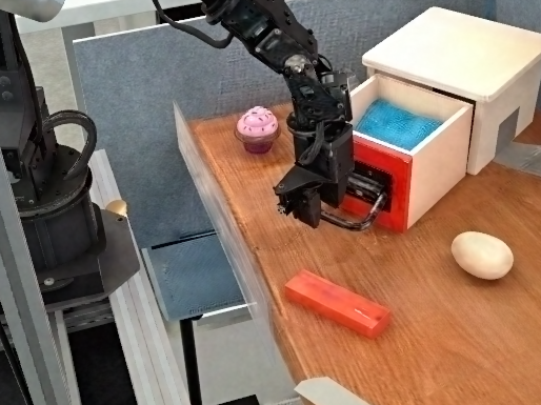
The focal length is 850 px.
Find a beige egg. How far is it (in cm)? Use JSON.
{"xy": [489, 256], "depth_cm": 74.2}
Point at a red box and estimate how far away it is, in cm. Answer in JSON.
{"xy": [361, 314], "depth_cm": 71.7}
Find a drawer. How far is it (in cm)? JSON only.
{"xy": [395, 190], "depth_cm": 79.9}
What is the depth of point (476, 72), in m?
0.859
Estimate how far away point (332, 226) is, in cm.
83.8
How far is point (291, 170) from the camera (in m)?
0.739
